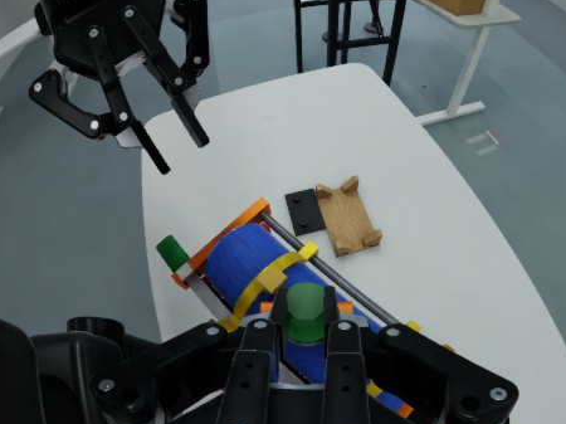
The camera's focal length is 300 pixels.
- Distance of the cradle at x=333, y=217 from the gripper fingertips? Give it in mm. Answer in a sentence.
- From the fingertips, the distance to the cradle at x=333, y=217 comes to 337 mm.
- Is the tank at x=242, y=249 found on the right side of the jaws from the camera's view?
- nope
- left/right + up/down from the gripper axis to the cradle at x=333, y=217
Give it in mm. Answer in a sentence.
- The in-plane displacement from the gripper axis to the cradle at x=333, y=217 amounts to 32 mm right and 31 mm down.
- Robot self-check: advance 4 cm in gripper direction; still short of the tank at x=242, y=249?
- yep
